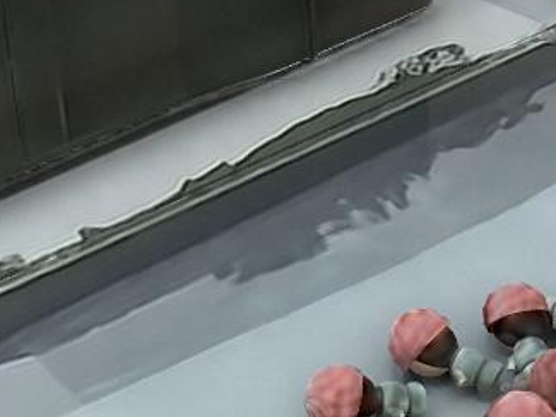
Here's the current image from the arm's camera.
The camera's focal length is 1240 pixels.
From where the camera is, is pixel (82, 110) the more distant one compared to pixel (202, 287)? -> Yes.
distance camera pixel (510, 209)
[cm] -> Around 43.4 cm.
How much distance separates the camera from pixel (522, 200) in cm? -> It's roughly 44.1 cm from the lens.
I want to know how far pixel (510, 209) is from pixel (428, 221). [cm] -> They're about 2.9 cm apart.
Estimate the true distance between pixel (194, 33) and pixel (522, 200). [cm] -> Roughly 14.4 cm in a straight line.
From where this photo was taken, how far away is pixel (428, 221) in cm? -> Looks like 43.2 cm.
i need the depth for pixel (16, 94)
[cm] -> 43.9 cm from the camera.
